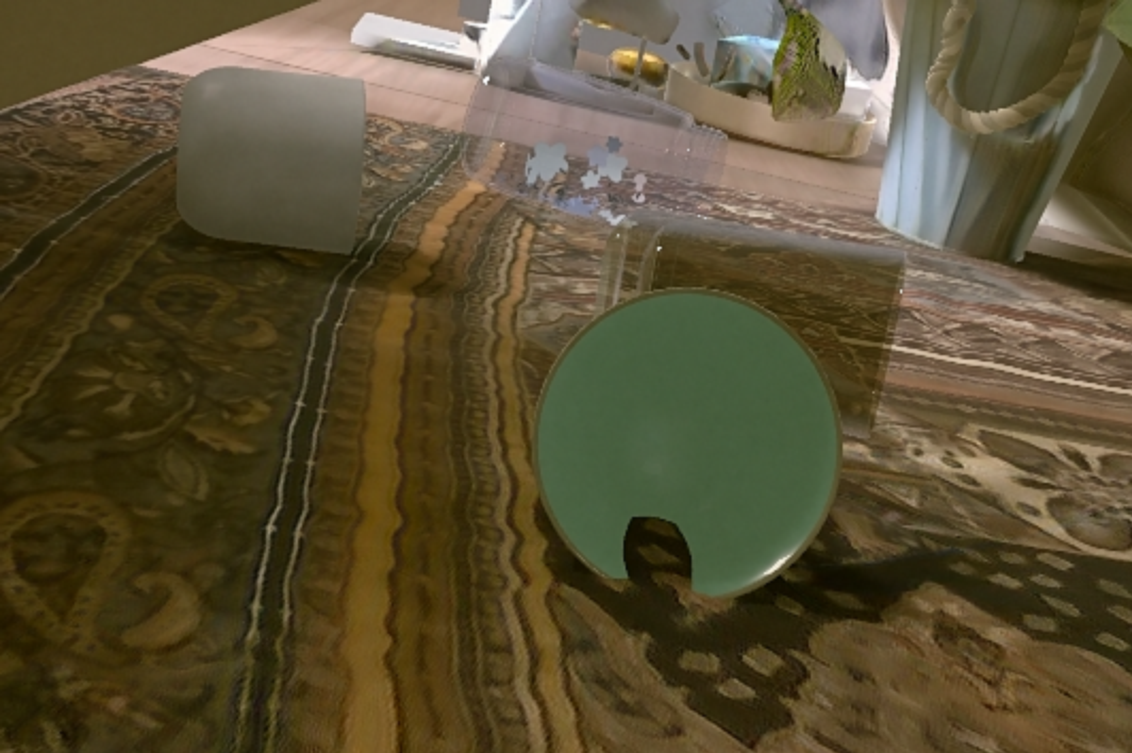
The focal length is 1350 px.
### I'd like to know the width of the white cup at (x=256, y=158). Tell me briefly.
2.6 in

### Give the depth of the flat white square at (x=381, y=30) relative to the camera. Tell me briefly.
It's roughly 43.7 in from the lens.

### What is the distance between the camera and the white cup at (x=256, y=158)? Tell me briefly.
Around 19.8 in.

